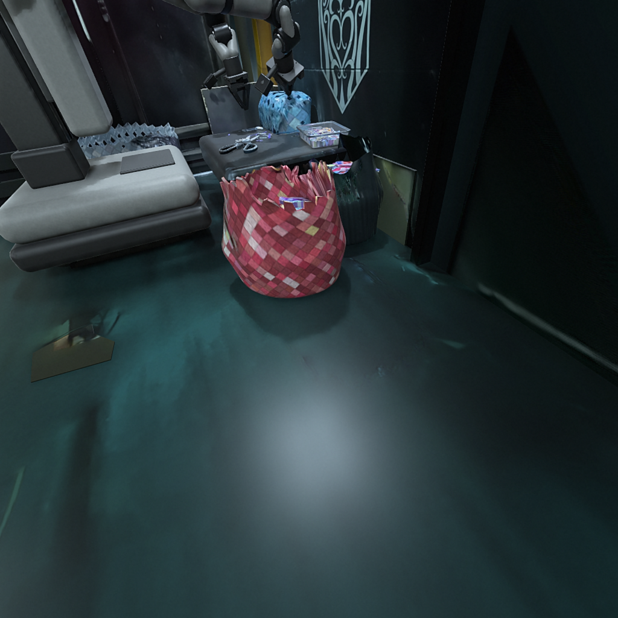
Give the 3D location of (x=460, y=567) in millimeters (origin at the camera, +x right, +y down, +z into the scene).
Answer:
(160, 273, 321)

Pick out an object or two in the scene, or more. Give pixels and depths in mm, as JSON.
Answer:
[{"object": "red woven basket", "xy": [273, 263], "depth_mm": 597}, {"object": "clear plastic tub", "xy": [321, 142], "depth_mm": 851}]

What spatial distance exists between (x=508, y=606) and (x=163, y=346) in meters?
0.614

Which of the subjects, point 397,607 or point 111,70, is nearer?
point 397,607

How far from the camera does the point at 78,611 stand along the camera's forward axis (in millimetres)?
318

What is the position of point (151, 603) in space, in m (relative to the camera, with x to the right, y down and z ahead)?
(-0.165, 0.309, 0.319)

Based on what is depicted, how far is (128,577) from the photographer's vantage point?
1.102 ft

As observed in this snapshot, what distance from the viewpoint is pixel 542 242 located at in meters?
0.496

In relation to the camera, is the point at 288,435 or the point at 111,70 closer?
the point at 288,435

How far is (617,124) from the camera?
0.370 metres

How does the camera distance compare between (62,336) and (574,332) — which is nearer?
(574,332)

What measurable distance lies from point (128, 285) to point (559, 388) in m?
0.925

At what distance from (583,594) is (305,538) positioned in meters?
0.279

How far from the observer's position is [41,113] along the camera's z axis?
29.39 inches

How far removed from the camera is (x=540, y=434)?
1.372 feet

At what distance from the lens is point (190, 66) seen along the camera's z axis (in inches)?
49.36

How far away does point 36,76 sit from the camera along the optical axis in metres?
0.703

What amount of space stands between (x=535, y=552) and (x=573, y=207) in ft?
1.464
